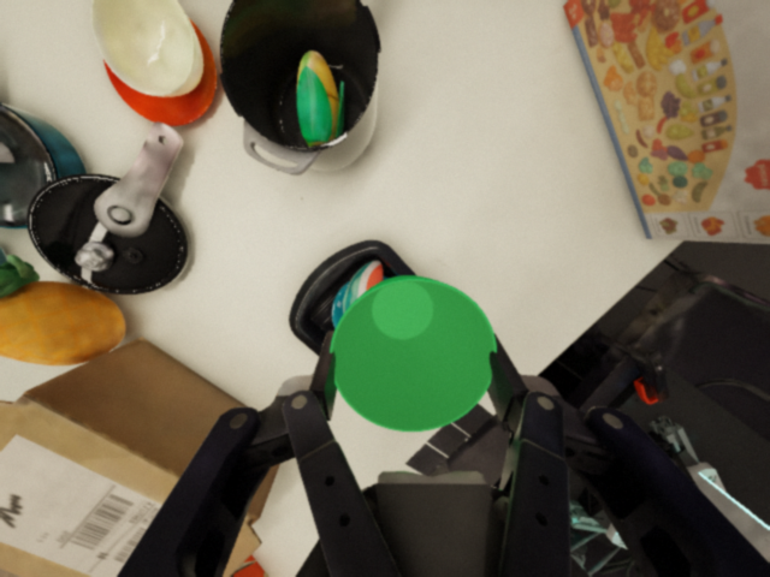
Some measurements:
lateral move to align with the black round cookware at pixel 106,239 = 0.290 m to the left
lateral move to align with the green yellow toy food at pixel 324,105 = 0.067 m to the left
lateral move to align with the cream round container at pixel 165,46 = 0.221 m to the left
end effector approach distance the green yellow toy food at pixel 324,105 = 0.159 m
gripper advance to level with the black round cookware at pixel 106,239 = 0.126 m
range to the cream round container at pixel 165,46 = 0.229 m
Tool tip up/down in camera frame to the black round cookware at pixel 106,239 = up
